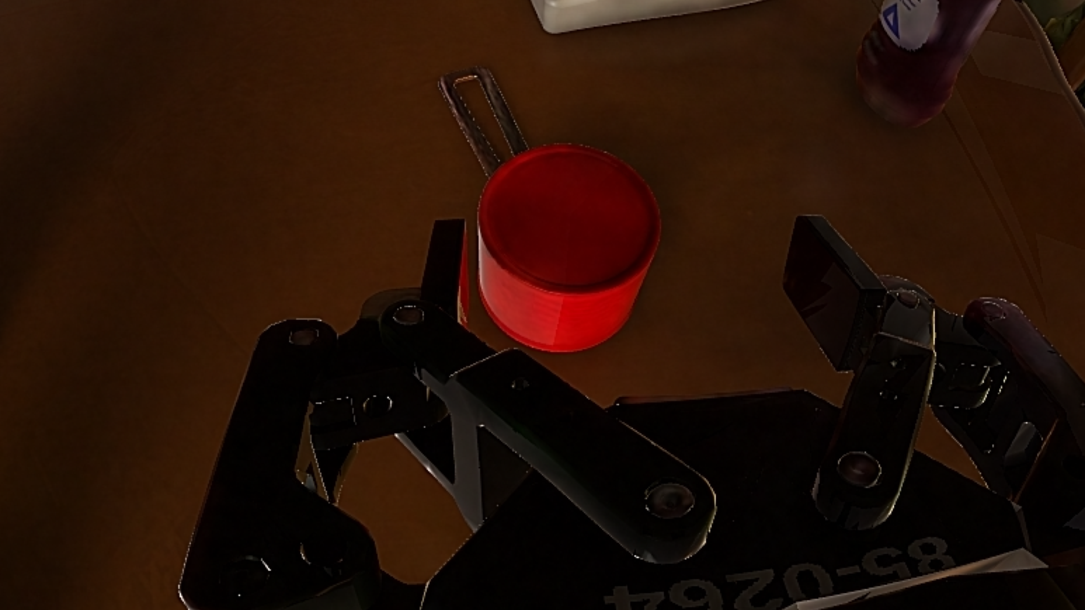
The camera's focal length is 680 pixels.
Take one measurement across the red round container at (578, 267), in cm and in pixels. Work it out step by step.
True size ≈ 4.8 cm
Opposite edges: (478, 218), (647, 184)
Size in pixels = √((647 - 478)² + (218 - 184)²) = 172 px
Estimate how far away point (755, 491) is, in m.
0.081
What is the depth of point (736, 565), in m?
0.070
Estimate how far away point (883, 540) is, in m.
0.071
